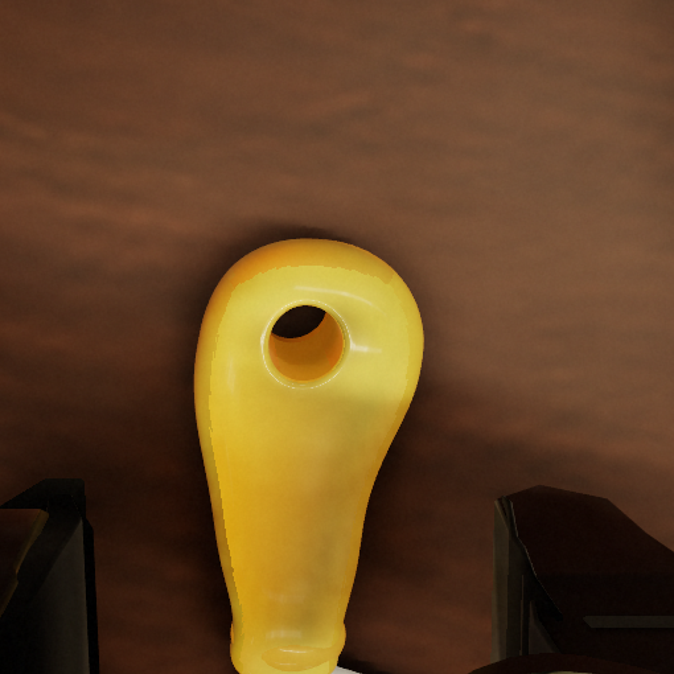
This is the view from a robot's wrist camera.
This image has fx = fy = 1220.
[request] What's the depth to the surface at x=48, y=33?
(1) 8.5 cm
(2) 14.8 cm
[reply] 2
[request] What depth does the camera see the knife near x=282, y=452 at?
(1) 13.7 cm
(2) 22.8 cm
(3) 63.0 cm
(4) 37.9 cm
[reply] 1
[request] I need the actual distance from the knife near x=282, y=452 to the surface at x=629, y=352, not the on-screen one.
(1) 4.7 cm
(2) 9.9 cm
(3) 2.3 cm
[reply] 1
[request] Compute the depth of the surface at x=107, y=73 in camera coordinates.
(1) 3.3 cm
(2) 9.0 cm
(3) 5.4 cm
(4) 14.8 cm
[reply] 4
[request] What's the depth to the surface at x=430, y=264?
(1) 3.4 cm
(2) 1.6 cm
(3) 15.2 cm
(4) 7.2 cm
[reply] 3
